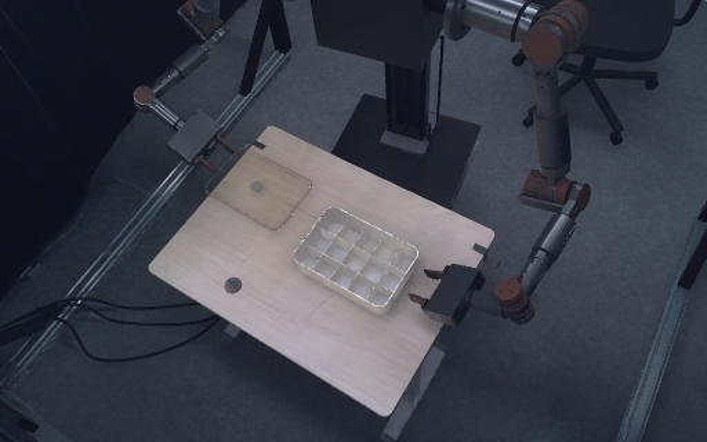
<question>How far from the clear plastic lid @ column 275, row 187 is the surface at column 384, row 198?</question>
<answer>1.1 ft</answer>
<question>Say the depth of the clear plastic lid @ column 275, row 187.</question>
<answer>6.1 ft</answer>
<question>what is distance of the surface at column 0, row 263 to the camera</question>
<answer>7.7 ft</answer>
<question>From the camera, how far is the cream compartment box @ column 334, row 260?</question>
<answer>5.5 ft</answer>
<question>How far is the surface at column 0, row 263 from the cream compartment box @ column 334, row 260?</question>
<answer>4.8 ft</answer>
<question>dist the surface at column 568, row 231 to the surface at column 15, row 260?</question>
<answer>6.9 ft</answer>
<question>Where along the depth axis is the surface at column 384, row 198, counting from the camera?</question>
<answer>6.0 ft</answer>
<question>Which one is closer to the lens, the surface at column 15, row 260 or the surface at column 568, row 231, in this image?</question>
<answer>The surface at column 568, row 231</answer>
